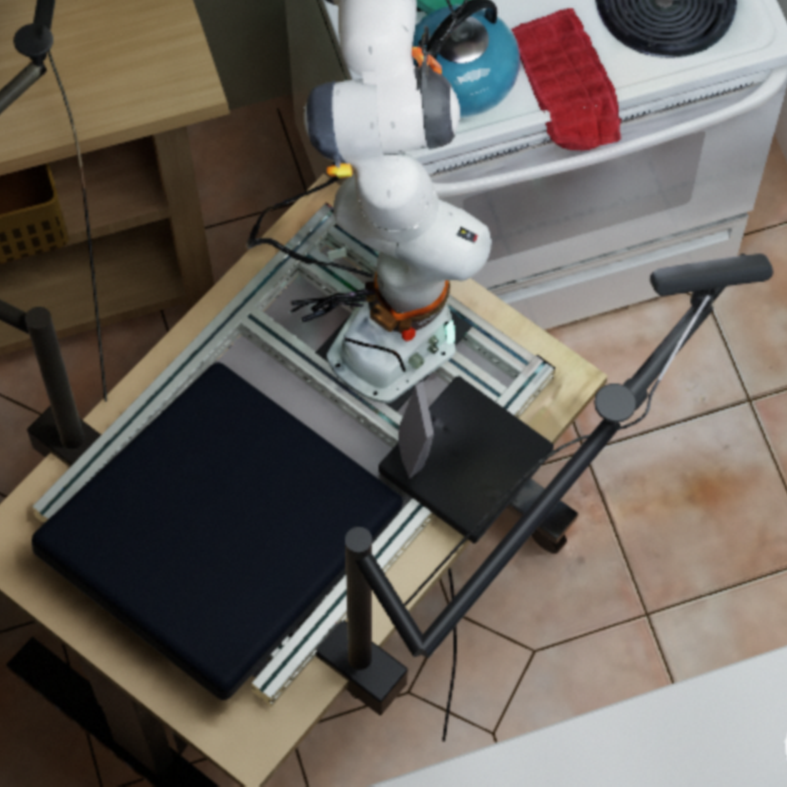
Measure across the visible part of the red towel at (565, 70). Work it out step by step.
True size ≈ 24.8 cm
Endpoints: (546, 16), (594, 148)
Size in the image = √((594 − 546)² + (148 − 16)²) = 140 px
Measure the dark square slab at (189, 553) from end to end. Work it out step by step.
True size ≈ 44.3 cm
Endpoints: (125, 626), (304, 423)
Size in the image = √((304 − 125)² + (626 − 423)²) = 271 px
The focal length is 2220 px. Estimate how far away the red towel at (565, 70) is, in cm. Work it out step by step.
Depth = focal length × true size ÷ size in the image = 2220 × 24.8 ÷ 140 = 393.3 cm
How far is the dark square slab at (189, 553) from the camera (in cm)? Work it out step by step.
Depth = focal length × true size ÷ size in the image = 2220 × 44.3 ÷ 271 = 362.9 cm
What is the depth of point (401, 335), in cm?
360.5
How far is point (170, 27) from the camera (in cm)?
380.0
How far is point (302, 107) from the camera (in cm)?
455.0
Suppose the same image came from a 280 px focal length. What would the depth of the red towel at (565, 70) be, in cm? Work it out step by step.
Depth = focal length × true size ÷ size in the image = 280 × 24.8 ÷ 140 = 49.6 cm
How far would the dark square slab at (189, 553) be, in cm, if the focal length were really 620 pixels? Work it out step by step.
Depth = focal length × true size ÷ size in the image = 620 × 44.3 ÷ 271 = 101.4 cm
